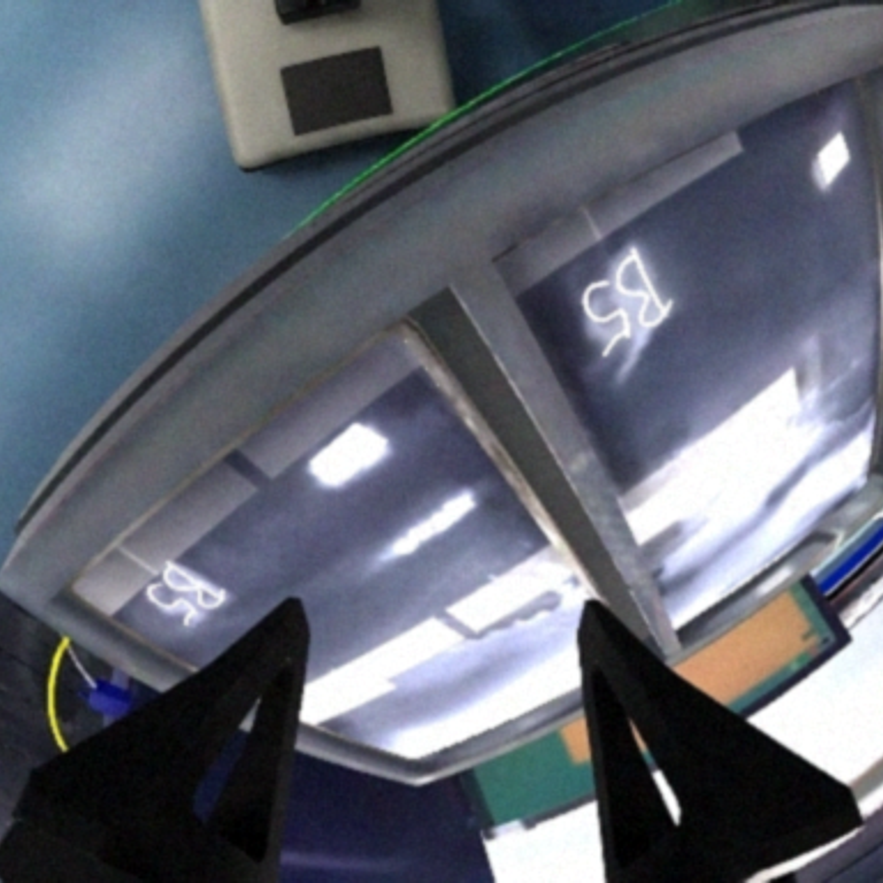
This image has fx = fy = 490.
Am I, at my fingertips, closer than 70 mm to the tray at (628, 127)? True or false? false
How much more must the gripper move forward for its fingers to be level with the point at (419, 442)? Approximately 5.2 cm.
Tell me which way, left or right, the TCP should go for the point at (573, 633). Hmm, right.
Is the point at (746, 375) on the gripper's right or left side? Right, as far as I can tell.
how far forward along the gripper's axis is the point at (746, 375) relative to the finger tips Approximately 7.9 cm.
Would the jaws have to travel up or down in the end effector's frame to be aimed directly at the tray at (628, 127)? It's up.
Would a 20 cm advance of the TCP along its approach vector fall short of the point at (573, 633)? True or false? false
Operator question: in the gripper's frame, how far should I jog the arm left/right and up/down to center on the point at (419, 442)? You'd move 0.8 cm left and 2.0 cm up.
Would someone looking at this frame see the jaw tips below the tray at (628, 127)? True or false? True.
